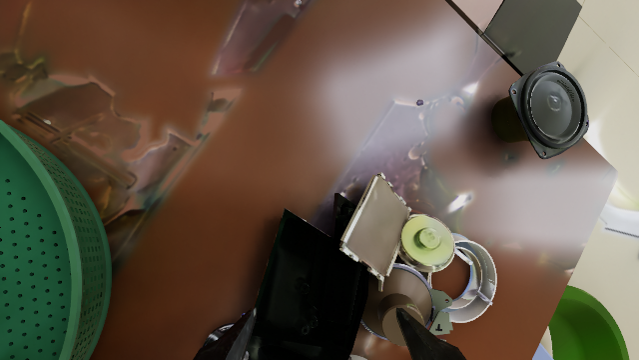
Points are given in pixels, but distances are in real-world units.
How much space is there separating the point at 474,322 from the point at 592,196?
221 millimetres

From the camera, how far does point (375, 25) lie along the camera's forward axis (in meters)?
0.212

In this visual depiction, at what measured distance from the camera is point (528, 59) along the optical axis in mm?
251

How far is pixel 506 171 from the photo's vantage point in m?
0.237

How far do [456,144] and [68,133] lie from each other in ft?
1.130

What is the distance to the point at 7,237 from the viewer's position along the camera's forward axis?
147 millimetres

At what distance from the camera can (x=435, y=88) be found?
0.732 ft

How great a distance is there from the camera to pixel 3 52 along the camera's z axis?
0.154 meters

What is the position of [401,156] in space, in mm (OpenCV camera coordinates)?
(83, -24, 213)

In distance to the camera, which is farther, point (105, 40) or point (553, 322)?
point (553, 322)

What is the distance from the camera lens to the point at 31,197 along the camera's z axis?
0.151 metres

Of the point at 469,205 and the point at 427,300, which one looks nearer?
the point at 427,300

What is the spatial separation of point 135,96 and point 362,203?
20.2 cm

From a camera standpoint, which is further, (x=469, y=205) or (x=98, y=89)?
(x=469, y=205)

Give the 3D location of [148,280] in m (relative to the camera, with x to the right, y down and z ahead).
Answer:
(-0.135, 0.079, 0.167)

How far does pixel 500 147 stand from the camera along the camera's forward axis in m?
0.237

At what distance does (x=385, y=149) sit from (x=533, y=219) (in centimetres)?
19.8

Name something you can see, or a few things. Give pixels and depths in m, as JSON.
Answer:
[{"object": "green round disc", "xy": [424, 236], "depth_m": 0.187}, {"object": "rectangular panel", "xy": [379, 235], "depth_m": 0.180}, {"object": "black large speaker", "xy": [561, 114], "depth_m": 0.205}]
